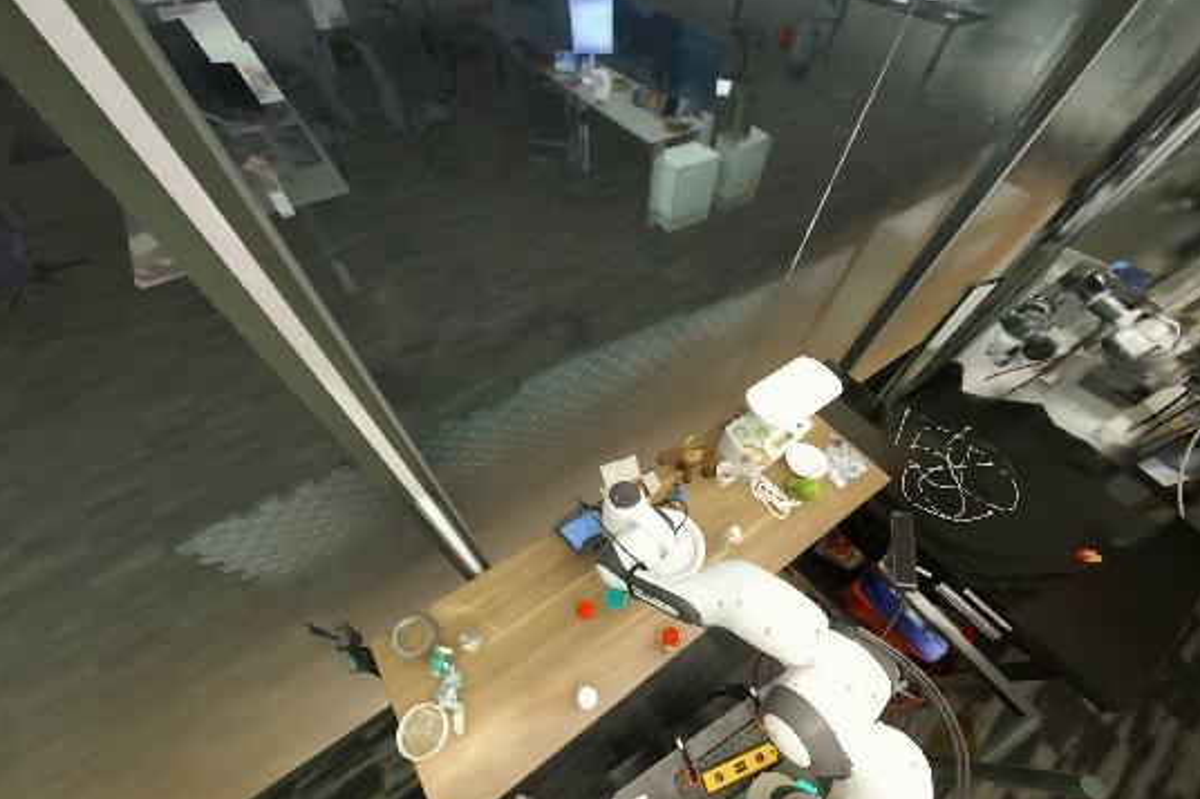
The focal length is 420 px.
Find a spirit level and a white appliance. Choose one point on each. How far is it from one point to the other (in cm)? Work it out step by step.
Spirit level: at (748, 757), depth ≈ 102.2 cm
White appliance: at (786, 419), depth ≈ 106.8 cm
Difference in the image plane ≈ 82.7 cm
Depth difference = 106.8 - 102.2 = 4.6 cm
Distance = √(difference in the image plane² + depth difference²) = √(82.7² + 4.6²) = 82.8 cm
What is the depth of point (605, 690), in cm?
101.3
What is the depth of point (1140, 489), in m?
1.46
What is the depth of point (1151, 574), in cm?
130.8
